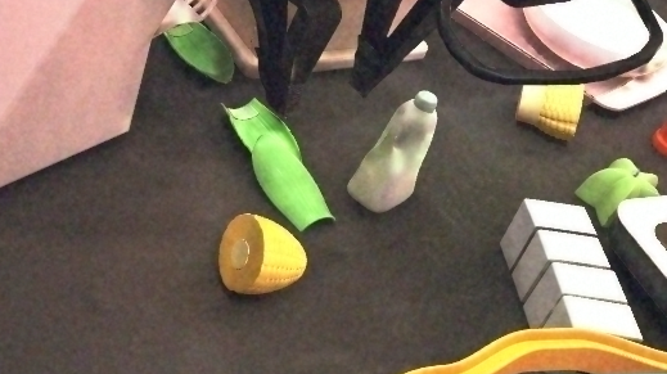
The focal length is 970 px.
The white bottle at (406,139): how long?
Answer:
I'd say 7.1 cm.
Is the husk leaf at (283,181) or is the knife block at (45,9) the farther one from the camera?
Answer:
The husk leaf is further.
